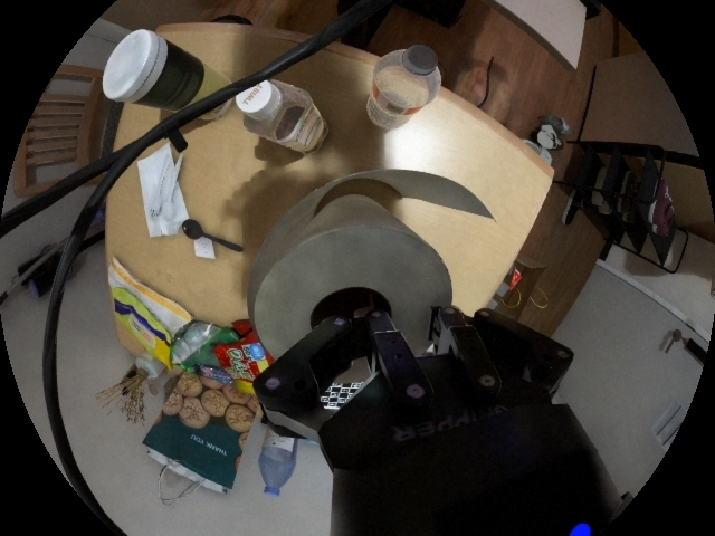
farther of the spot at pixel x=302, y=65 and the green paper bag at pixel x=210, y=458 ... The green paper bag at pixel x=210, y=458.
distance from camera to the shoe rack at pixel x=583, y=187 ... 822 mm.
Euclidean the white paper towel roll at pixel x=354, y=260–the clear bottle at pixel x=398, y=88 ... 170 mm.
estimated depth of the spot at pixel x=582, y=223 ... 1154 mm.
